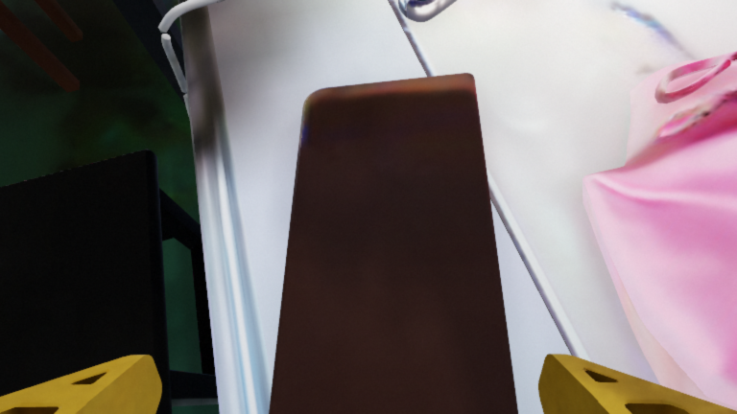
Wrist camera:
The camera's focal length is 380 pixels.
Question: In the image from the wrist camera, what shift lines the gripper up on the point at column 320, row 402?
Answer: left by 0.4in / down by 1.1in

Question: In the image from the wrist camera, what shift lines the gripper up on the point at column 163, row 23?
Answer: left by 4.2in / up by 2.9in

Question: In the image from the wrist camera, what shift lines the gripper up on the thin white cord at pixel column 173, row 15?
Answer: left by 4.0in / up by 3.1in

Question: In the image from the wrist camera, what shift lines the gripper up on the point at column 443, row 66?
Answer: right by 1.7in / up by 2.2in

Question: Forward gap along the approach axis between gripper tips and the thin white cord at pixel column 173, row 15?
Answer: 6.4in

Question: Looking at this frame, should the TCP go left to align with the dark brown phone at pixel column 425, row 308?
Answer: no

